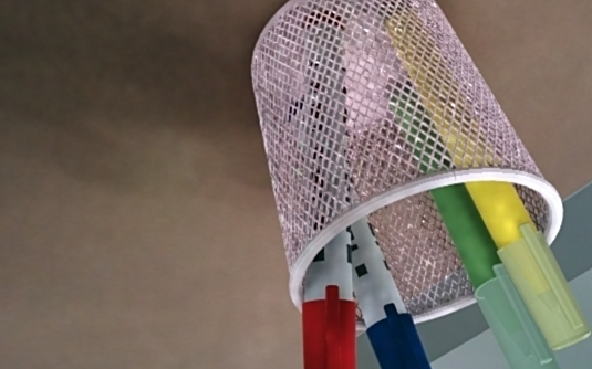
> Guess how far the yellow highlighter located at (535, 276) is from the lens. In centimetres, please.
19.4 centimetres
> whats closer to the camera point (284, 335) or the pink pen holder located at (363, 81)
The pink pen holder located at (363, 81)
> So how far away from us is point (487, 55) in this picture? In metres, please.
0.267 metres
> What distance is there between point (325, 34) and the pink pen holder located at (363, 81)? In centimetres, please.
4.5 centimetres
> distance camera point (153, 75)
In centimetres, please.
24.1 centimetres
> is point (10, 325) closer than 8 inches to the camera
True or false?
False
